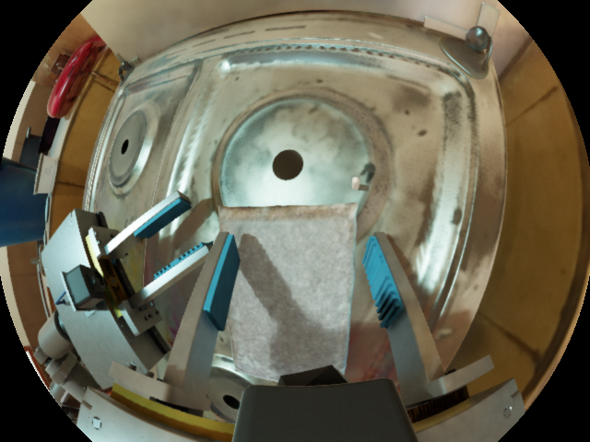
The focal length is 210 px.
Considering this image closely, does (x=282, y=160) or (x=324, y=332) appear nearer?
(x=324, y=332)

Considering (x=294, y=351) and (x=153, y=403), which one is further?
(x=294, y=351)

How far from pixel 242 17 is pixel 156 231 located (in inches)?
8.92

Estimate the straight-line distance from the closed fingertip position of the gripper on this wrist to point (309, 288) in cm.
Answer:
2.3

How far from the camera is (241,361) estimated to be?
129mm

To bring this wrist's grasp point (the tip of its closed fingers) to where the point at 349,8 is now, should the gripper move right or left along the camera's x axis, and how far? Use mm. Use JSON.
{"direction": "right", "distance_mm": 43}

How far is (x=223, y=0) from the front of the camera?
112mm

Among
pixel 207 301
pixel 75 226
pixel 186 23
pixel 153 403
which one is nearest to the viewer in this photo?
pixel 153 403

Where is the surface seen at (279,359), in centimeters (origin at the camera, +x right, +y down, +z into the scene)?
(-1.0, 9.6, 12.0)

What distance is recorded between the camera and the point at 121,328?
9.7 centimetres

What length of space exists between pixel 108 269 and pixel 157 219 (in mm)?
68

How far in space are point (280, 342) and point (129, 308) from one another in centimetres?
11.2

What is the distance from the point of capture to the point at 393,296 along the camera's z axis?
7.5cm

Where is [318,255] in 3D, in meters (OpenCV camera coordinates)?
(0.013, 0.019, 0.111)

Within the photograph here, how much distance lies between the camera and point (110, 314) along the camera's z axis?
0.096m

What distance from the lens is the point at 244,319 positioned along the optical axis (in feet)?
0.412

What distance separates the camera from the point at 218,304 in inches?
3.10

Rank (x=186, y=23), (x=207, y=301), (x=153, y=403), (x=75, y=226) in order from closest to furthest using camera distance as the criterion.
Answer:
(x=153, y=403) → (x=207, y=301) → (x=75, y=226) → (x=186, y=23)

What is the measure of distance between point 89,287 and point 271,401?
0.451ft

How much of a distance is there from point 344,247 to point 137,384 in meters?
0.110

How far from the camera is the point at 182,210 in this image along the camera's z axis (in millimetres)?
138

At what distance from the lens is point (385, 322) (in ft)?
0.261

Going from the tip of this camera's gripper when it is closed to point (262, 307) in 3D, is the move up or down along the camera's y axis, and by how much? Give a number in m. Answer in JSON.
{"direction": "down", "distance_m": 0.039}

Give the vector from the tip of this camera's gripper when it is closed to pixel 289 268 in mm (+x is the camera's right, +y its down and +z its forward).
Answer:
(-7, 12, 2)

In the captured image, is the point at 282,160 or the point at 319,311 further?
the point at 282,160

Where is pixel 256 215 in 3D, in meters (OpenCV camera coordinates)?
(-0.023, -0.004, 0.123)

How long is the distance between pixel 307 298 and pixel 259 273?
0.033 metres
